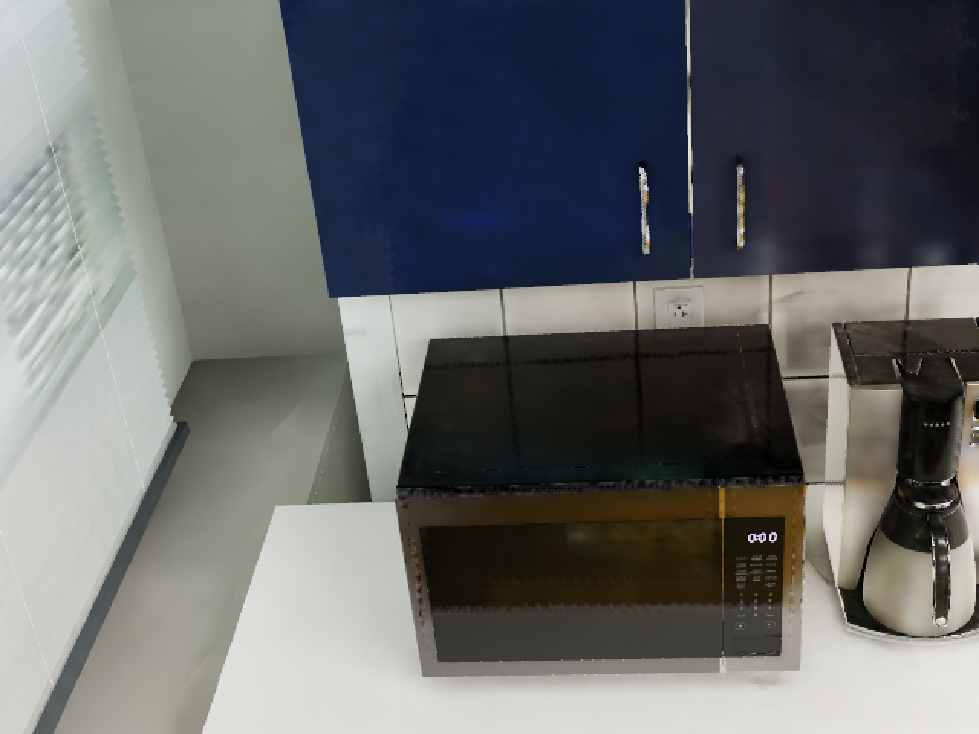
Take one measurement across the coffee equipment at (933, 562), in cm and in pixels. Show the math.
Physical size ~ 13.7 cm
Edges: (869, 554), (974, 567)
Size in pixels = sqrt((974 - 869)**2 + (567 - 554)**2) = 106 px
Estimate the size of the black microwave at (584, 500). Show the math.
Physical size ~ 50.8 cm
Edges: (395, 504), (806, 497)
Size in pixels = sqrt((806 - 395)**2 + (504 - 497)**2) = 411 px
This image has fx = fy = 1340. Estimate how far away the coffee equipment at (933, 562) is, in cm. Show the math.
Distance = focal length * physical size / size in pixels = 1340 * 13.7 / 106 = 173.2 cm
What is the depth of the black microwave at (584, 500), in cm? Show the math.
Distance = focal length * physical size / size in pixels = 1340 * 50.8 / 411 = 165.6 cm
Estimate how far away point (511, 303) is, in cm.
204.5
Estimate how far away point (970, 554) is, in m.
1.813
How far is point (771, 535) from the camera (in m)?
1.673
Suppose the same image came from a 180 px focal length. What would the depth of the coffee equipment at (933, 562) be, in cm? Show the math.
Distance = focal length * physical size / size in pixels = 180 * 13.7 / 106 = 23.3 cm
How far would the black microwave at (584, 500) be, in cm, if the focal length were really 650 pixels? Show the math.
Distance = focal length * physical size / size in pixels = 650 * 50.8 / 411 = 80.3 cm
